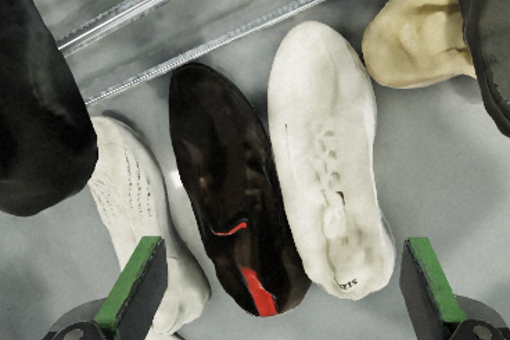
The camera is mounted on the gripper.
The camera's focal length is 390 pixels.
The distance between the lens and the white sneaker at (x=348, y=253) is 35 centimetres.
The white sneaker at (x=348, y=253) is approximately 9 centimetres in width.
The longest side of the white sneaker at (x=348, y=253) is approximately 25 centimetres.
